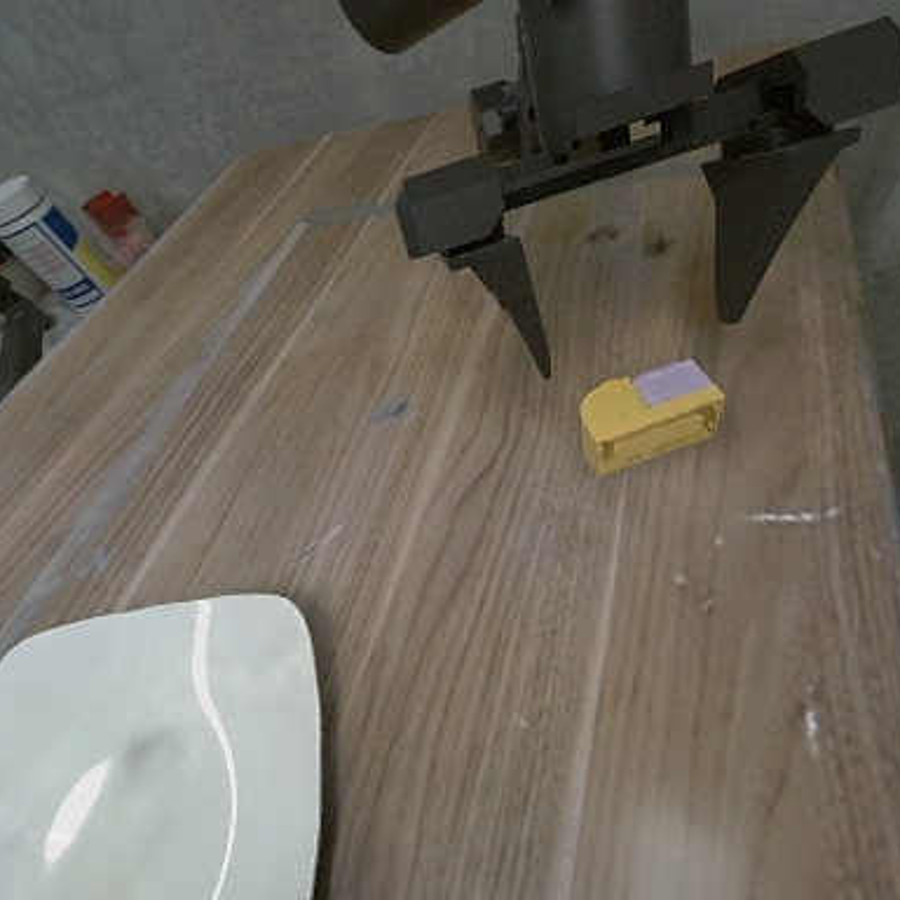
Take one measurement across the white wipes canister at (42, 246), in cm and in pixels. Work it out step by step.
Physical span: about 10.1 cm
Opposite edges: (26, 263), (69, 220)
Span in pixels = sqrt((69 - 26)^2 + (263 - 220)^2) = 61 px
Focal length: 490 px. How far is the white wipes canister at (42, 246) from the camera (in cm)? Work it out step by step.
Distance from the camera = focal length * physical span / span in pixels = 490 * 10.1 / 61 = 81.1 cm
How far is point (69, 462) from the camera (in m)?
0.419
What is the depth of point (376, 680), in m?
0.236
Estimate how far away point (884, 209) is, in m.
0.574
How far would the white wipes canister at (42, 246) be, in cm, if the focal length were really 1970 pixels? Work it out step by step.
Distance from the camera = focal length * physical span / span in pixels = 1970 * 10.1 / 61 = 326.2 cm
